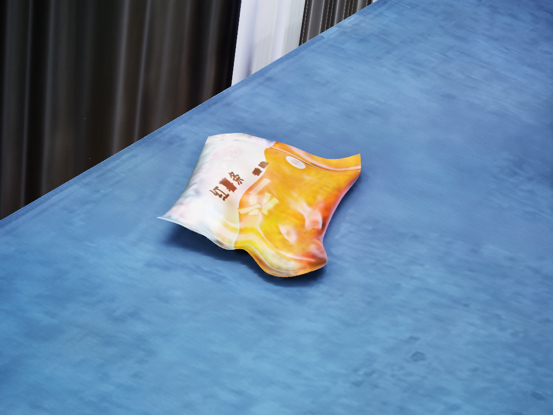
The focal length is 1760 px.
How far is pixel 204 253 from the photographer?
3.360 feet

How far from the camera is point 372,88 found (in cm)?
119.3

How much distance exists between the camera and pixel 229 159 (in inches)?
41.78

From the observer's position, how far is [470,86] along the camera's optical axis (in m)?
1.208

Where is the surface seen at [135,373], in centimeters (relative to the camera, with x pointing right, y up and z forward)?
(-7.5, -8.8, 93.2)

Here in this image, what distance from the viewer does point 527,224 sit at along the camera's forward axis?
3.541 feet

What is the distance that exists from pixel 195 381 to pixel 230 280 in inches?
3.58

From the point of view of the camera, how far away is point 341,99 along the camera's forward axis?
1.178m

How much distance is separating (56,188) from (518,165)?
0.974 feet

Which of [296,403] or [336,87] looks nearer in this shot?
[296,403]

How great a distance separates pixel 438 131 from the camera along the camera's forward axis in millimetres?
1157

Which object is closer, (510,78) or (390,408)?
(390,408)

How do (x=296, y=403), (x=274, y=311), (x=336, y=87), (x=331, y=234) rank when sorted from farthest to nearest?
(x=336, y=87), (x=331, y=234), (x=274, y=311), (x=296, y=403)

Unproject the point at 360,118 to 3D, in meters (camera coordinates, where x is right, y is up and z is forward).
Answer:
(0.055, 0.059, 1.161)

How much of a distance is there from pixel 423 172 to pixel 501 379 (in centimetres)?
19.9

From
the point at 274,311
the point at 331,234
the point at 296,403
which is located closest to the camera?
the point at 296,403

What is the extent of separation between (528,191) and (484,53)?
0.558 ft

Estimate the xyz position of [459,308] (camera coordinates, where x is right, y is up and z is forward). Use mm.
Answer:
(105, -58, 1004)

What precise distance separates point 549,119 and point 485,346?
0.836ft

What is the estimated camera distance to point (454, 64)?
1231 mm

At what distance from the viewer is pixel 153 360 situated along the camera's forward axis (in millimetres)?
942

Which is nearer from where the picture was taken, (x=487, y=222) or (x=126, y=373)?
(x=126, y=373)

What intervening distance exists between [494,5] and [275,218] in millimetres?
354
